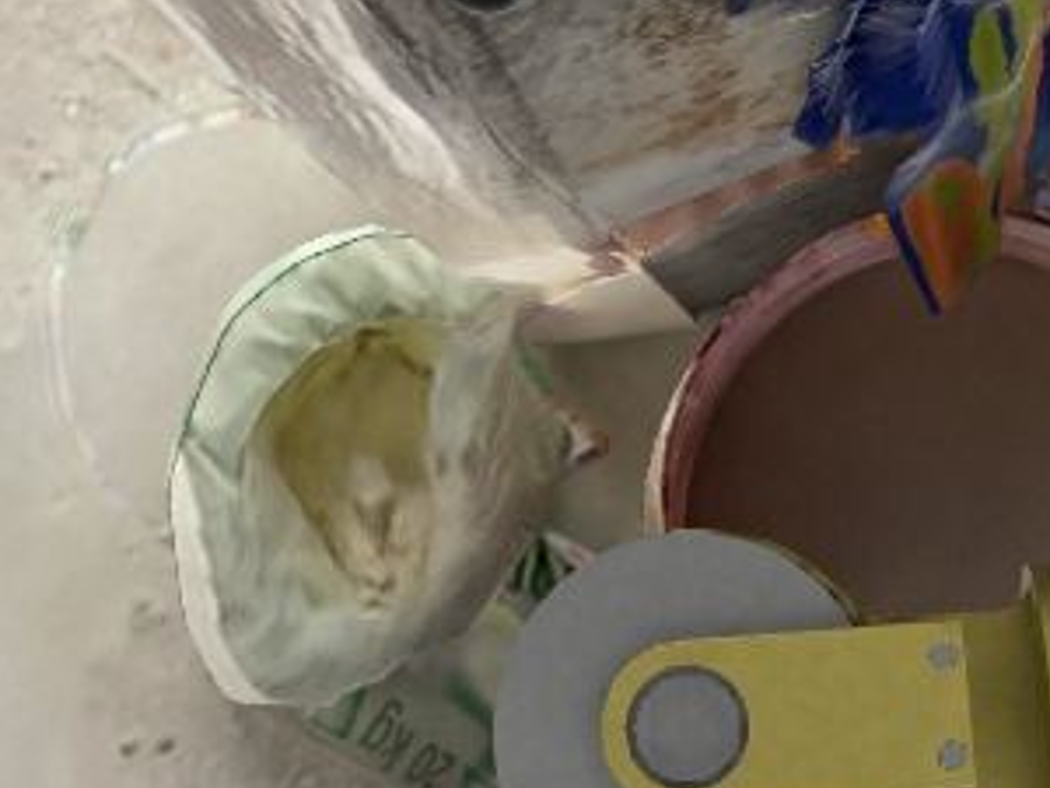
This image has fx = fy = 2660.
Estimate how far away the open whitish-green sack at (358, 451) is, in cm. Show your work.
Real span: about 33.2 cm
Edges: (343, 762), (370, 224)
Span in pixels = sqrt((370 - 343)^2 + (762 - 224)^2) = 539 px
Distance from the camera = focal length * real span / span in pixels = 2660 * 33.2 / 539 = 163.8 cm
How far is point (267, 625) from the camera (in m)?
1.476
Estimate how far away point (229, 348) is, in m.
1.543
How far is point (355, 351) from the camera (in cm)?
170.0
